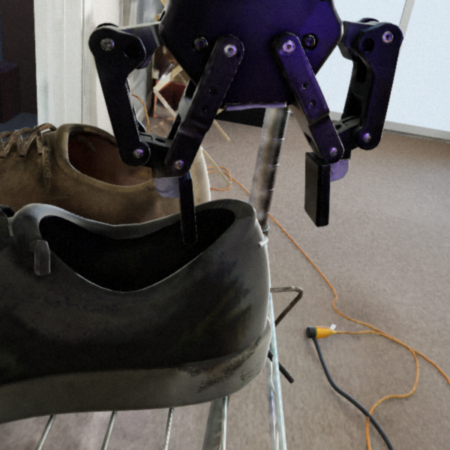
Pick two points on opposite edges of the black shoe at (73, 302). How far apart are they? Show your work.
Real size ≈ 11.0 cm
Endpoints: (58, 207), (91, 411)
Size in the image = √((91 − 58)² + (411 − 207)²) = 207 px
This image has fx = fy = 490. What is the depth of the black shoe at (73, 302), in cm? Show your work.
Distance from the camera = focal length × real size / size in the image = 490 × 11.0 / 207 = 26.0 cm
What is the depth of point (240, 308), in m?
0.275
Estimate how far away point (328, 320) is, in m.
1.398
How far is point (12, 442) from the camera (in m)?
0.879
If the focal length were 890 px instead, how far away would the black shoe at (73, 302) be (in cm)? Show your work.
Distance from the camera = focal length × real size / size in the image = 890 × 11.0 / 207 = 47.3 cm
